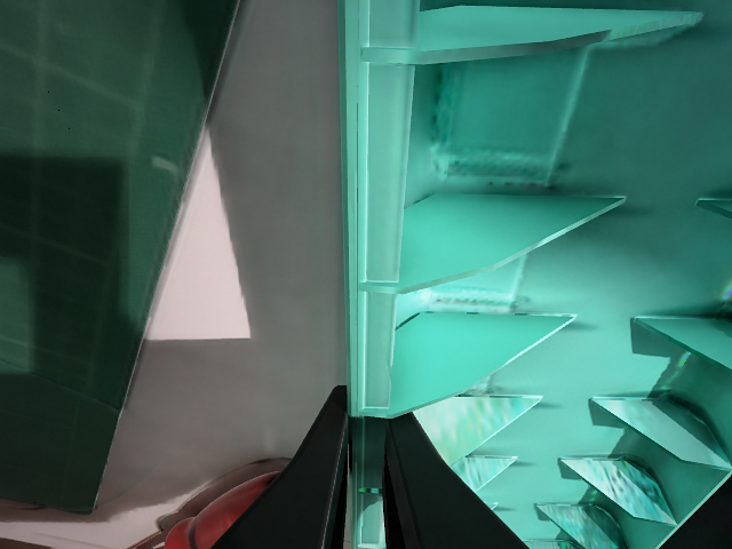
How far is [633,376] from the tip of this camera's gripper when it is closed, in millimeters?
76

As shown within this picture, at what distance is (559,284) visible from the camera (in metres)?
0.106

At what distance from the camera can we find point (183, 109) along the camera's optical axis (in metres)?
0.100

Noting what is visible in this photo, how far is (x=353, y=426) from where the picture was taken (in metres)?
0.093

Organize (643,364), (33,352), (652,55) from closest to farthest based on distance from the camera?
(652,55) → (643,364) → (33,352)

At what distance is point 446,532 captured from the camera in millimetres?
57

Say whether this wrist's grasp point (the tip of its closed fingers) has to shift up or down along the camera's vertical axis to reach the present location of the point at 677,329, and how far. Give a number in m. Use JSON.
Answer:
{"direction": "up", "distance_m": 0.018}

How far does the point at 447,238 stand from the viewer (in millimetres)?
78

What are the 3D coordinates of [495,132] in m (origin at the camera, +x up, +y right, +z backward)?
(0.026, 0.024, -0.084)

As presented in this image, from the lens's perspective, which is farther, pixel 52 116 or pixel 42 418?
pixel 42 418

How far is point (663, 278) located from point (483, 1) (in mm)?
74

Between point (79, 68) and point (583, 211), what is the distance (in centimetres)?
10.7

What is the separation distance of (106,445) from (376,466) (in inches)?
5.87

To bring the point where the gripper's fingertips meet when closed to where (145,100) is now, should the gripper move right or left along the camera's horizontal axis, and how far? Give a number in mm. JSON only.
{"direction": "left", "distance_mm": 48}

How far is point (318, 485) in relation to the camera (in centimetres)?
6.7

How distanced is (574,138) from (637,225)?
26 millimetres

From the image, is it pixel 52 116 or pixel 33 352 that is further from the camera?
pixel 33 352

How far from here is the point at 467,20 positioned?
0.061m

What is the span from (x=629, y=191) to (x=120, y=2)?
10.6 centimetres

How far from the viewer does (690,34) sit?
73 mm

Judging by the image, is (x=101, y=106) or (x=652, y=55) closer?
(x=652, y=55)

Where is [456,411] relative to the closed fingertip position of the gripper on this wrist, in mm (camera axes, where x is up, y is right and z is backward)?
(-6, 26, -16)

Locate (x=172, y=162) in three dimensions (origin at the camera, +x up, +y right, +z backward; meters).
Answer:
(0.027, -0.046, -0.109)

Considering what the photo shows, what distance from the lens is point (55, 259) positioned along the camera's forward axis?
129 millimetres

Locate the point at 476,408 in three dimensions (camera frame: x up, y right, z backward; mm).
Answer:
(-38, 31, -128)

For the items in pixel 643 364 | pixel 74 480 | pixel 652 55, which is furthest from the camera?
pixel 74 480

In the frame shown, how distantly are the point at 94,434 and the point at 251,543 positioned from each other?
17.0cm
